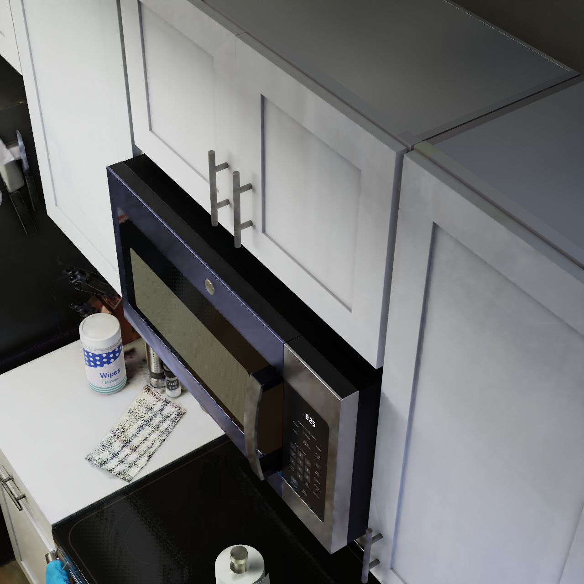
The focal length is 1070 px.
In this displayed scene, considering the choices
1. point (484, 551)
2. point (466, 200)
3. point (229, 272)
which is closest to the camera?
point (466, 200)

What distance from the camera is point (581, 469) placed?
1.327 m

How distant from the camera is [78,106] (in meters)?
2.280

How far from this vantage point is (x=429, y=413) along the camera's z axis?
5.180 feet

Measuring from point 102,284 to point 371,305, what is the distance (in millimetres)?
1460

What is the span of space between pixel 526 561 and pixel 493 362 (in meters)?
0.321

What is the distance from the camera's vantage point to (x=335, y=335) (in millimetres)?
1738

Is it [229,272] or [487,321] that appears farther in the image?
[229,272]

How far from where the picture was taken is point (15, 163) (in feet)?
8.784

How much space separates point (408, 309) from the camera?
4.934ft

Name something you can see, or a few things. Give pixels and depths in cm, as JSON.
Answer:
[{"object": "cabinet door", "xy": [169, 101], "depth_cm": 189.2}, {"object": "kitchen knife", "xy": [7, 163], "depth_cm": 266.4}, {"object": "white patterned cloth", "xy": [129, 456], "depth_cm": 275.8}]

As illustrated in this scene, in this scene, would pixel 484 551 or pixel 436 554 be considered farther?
pixel 436 554

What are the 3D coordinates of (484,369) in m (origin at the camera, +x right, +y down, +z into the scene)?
(0.255, 0.103, 1.417)

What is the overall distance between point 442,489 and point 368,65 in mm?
646

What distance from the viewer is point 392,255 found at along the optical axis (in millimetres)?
1495

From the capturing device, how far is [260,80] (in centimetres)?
158.5

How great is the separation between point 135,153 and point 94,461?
969 millimetres

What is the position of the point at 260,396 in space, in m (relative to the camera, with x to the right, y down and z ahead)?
(-0.052, 0.175, 1.791)
